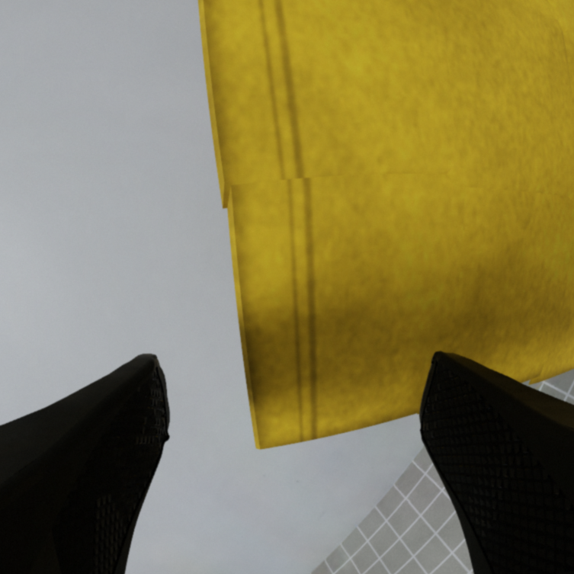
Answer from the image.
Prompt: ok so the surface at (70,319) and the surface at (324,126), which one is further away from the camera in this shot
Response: The surface at (70,319)

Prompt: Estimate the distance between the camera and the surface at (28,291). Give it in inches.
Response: 9.7 in

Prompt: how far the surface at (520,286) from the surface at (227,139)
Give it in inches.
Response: 4.3 in

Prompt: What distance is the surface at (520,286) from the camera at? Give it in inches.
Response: 4.0 in

